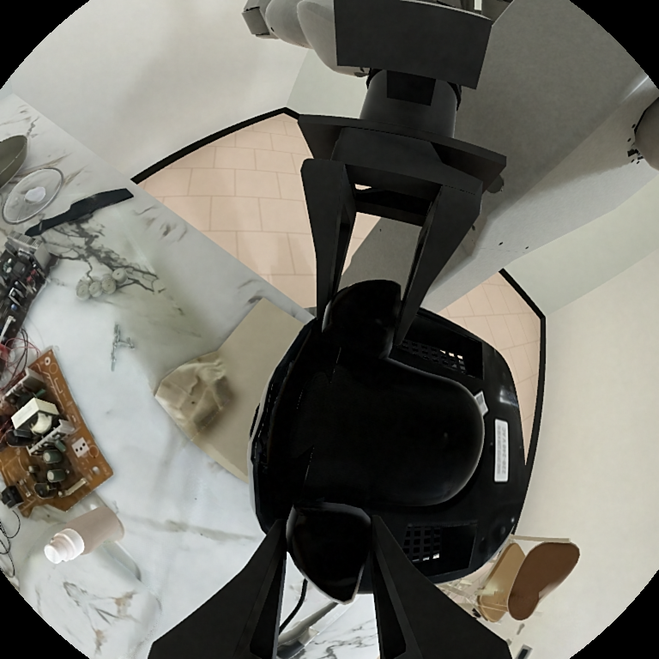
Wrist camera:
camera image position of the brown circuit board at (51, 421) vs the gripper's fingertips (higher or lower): Higher
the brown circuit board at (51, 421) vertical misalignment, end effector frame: Down: 41 millimeters
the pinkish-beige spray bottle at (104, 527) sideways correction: Left: 203 millimeters
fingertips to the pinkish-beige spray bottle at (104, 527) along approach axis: 22 millimeters
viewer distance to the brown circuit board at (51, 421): 183 millimeters
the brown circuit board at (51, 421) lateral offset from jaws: Left: 296 millimeters
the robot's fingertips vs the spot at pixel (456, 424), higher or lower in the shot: Lower
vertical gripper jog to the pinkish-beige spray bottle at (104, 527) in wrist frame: Down: 108 millimeters
